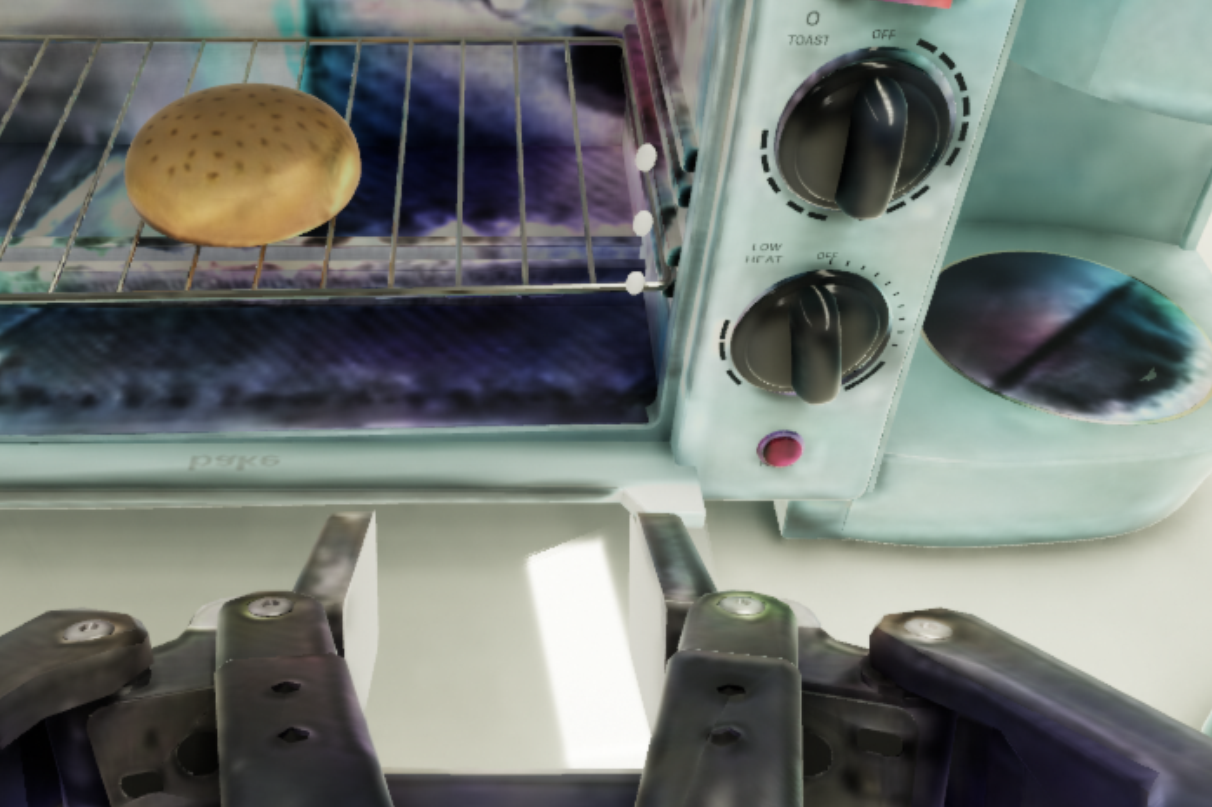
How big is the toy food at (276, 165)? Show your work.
Physical size: about 6.4 cm
Endpoints: (125, 165), (359, 165)
Size in the image = 359 - 125 = 234 px
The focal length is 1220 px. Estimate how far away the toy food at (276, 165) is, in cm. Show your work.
Depth = focal length * physical size / size in the image = 1220 * 6.4 / 234 = 33.4 cm
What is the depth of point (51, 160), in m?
0.444
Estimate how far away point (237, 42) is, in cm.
42.1
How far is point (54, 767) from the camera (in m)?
0.135
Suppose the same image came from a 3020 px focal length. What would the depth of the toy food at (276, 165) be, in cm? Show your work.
Depth = focal length * physical size / size in the image = 3020 * 6.4 / 234 = 82.6 cm
